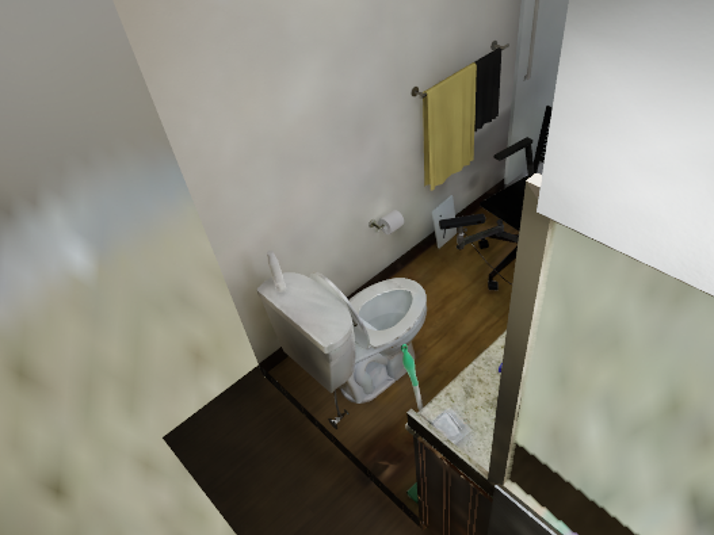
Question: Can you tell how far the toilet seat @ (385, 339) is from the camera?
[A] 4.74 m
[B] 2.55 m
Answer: B

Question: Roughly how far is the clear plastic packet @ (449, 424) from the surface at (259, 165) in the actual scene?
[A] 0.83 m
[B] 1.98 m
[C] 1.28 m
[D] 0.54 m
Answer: C

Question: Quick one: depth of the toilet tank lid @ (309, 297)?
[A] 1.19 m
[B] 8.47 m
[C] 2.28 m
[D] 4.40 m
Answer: C

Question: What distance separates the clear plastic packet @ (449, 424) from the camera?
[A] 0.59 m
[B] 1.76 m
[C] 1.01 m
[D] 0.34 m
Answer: B

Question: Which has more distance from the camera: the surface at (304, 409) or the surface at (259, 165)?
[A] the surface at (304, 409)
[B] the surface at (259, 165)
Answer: A

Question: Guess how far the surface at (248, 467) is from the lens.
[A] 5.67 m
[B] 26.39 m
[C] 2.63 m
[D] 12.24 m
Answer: C

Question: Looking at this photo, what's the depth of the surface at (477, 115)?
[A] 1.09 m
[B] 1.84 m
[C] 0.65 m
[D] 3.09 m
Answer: D

